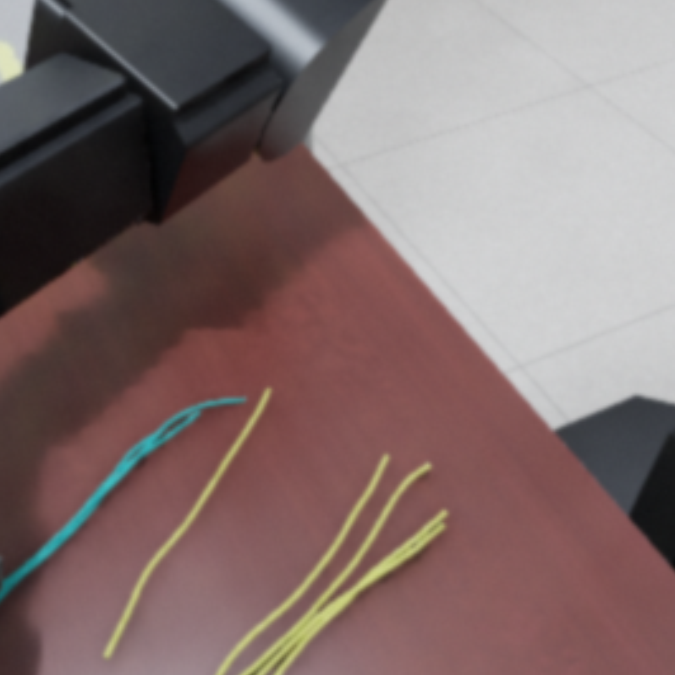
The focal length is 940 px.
| larger camera distance the spot at (478,150) or the spot at (82,31) | the spot at (478,150) |
| the spot at (478,150) to the spot at (82,31) dist | 158cm |
| distance from camera to the spot at (82,610) | 43cm |
| the spot at (645,244) vs the spot at (346,95) nearer camera | the spot at (645,244) |
| the spot at (447,123) depth | 201cm |
| line length the spot at (392,427) to the spot at (447,123) | 159cm |
| depth of the spot at (392,427) | 51cm |
